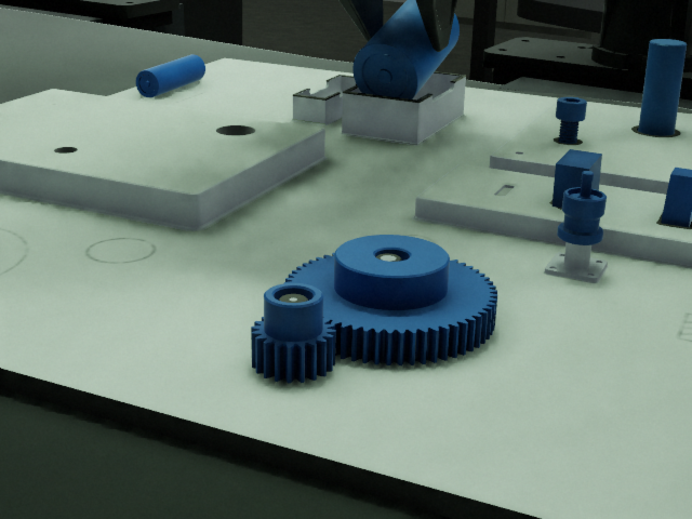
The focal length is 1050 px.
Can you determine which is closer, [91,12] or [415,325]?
[415,325]

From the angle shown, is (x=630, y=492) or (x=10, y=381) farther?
(x=10, y=381)

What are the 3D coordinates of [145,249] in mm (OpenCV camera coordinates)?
(-68, -4, 357)

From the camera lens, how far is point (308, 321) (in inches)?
10.65

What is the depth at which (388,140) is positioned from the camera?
0.490 m

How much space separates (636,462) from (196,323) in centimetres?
13.0

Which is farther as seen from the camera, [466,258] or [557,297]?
[466,258]

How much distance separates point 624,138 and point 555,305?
0.569 feet

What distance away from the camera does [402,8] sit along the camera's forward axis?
1.671 feet

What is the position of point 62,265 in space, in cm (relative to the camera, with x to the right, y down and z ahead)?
(-9.3, 0.2, 34.2)

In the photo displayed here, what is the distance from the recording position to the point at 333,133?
50.1 cm

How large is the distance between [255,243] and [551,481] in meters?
0.162

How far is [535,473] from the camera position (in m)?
0.236

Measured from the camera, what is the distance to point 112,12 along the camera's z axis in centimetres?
82.9

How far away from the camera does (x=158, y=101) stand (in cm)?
55.3

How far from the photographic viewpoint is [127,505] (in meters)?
0.233

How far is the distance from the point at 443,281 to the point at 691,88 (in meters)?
0.378
